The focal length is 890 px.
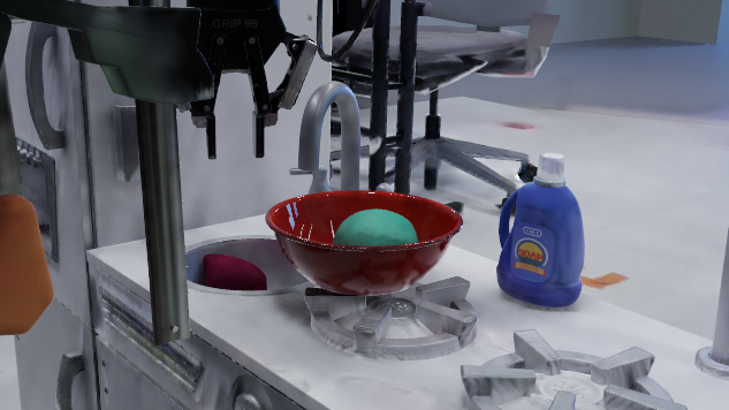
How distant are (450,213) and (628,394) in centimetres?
23.2

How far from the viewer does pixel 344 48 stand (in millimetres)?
700

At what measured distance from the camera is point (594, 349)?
0.668 m

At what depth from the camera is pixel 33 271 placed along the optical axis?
0.369m

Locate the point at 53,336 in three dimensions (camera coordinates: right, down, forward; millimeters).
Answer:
(-345, 146, 973)

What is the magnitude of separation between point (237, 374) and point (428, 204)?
0.220m

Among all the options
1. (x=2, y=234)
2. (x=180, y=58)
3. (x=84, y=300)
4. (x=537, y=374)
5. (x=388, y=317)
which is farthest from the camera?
(x=84, y=300)

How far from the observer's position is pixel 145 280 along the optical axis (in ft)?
2.550

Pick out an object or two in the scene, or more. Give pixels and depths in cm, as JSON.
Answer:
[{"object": "toy tap spout", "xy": [339, 90], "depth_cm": 82.2}, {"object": "blue bottle", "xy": [547, 243], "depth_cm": 72.3}, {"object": "red bowl", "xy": [297, 226], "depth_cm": 75.5}]

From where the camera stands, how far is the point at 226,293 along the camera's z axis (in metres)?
0.751

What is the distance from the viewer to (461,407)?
0.578 m

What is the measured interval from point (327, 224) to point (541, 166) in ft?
0.621

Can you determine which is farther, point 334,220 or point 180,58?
point 334,220

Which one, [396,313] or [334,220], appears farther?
[334,220]

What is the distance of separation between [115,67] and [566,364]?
0.392 m

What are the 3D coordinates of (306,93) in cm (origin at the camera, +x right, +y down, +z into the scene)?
(-6.4, -12.3, 98.0)

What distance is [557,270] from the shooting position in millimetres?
724

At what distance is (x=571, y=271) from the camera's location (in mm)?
724
